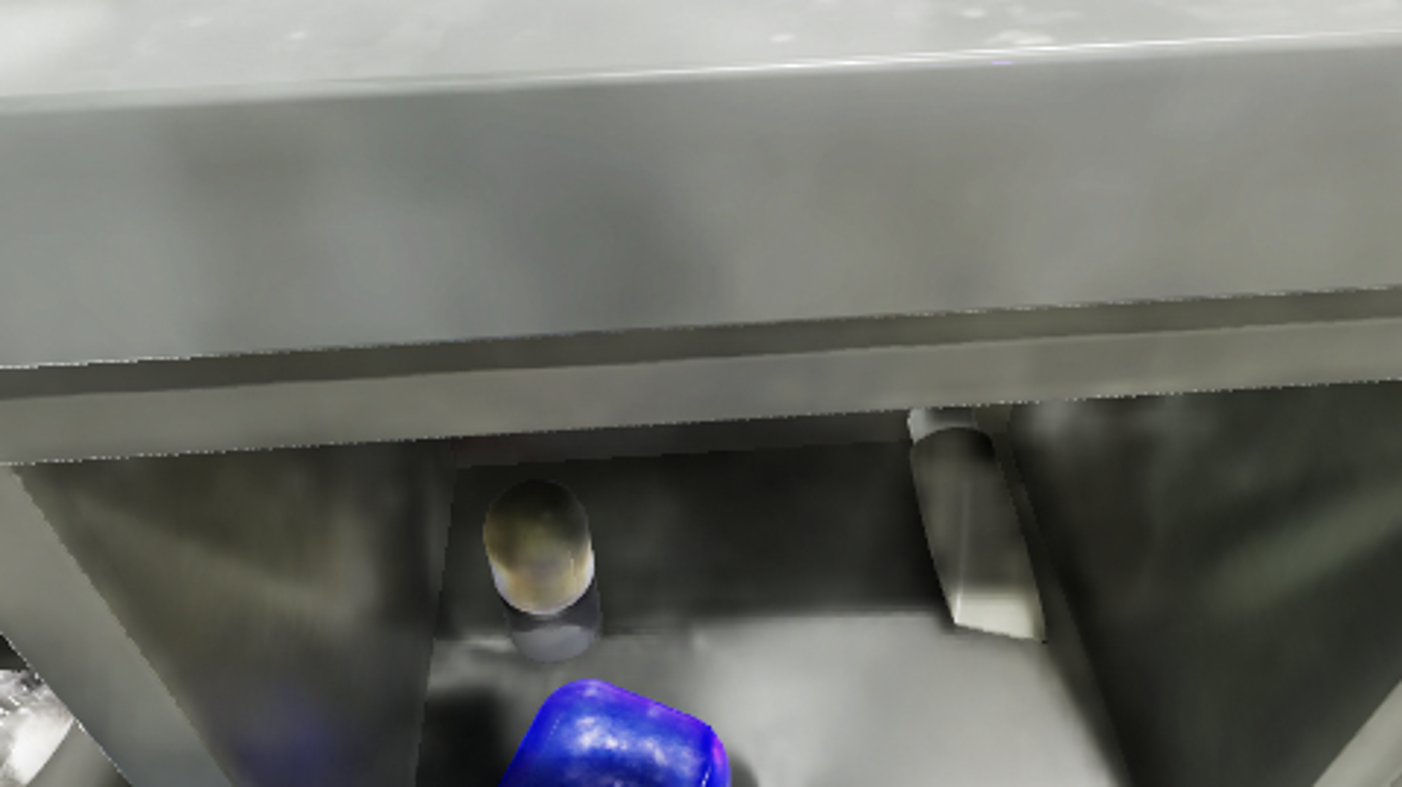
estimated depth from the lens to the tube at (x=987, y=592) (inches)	15
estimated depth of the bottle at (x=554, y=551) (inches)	13
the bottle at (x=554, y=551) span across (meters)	0.03
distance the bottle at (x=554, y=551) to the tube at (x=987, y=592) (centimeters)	16
